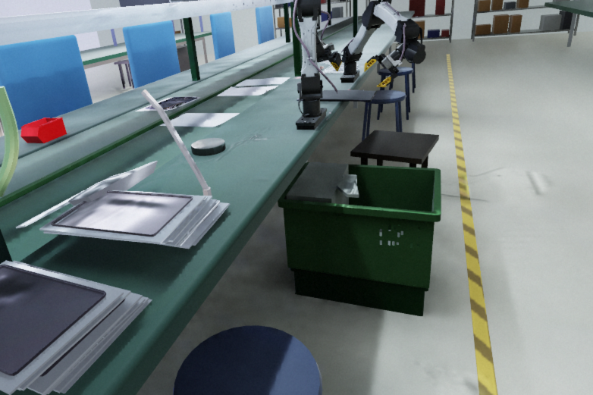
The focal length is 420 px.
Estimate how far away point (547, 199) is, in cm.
226.6
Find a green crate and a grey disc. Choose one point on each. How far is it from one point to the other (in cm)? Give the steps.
Green crate: at (333, 225), depth ≈ 153.0 cm
Grey disc: at (215, 145), depth ≈ 132.2 cm
Offset across the image ≈ 49.8 cm
Depth offset = 153.0 − 132.2 = 20.8 cm
Distance = √(offset across the image² + depth offset²) = √(49.8² + 20.8²) = 54.0 cm
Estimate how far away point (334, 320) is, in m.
1.592
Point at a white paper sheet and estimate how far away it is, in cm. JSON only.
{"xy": [195, 120], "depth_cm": 176.9}
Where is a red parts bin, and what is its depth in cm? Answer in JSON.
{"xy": [32, 130], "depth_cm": 166.1}
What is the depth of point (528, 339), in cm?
141.7
